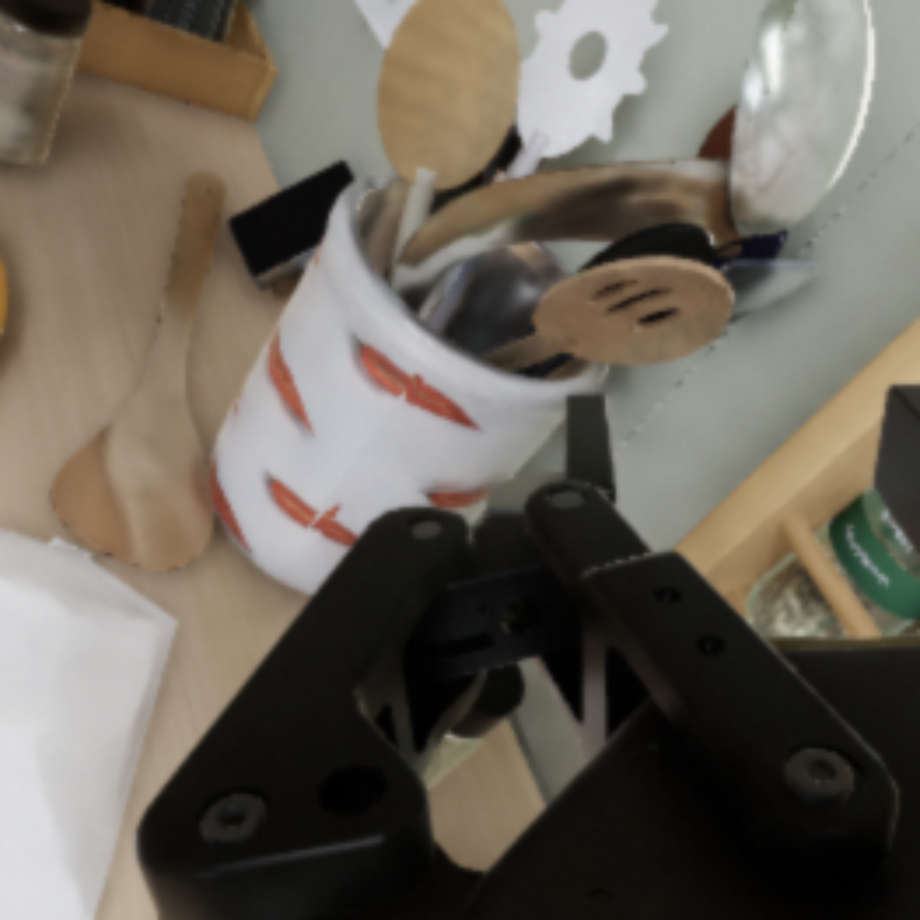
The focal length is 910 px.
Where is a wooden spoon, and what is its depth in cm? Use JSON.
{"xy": [435, 148], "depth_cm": 38.0}
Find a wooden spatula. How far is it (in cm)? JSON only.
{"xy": [145, 491], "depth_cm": 44.4}
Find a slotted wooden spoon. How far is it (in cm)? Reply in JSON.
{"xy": [564, 323], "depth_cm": 34.3}
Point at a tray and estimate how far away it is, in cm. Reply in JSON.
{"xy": [208, 71], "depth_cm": 67.7}
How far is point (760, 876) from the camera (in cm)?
7.4
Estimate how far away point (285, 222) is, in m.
0.60
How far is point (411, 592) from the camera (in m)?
0.11
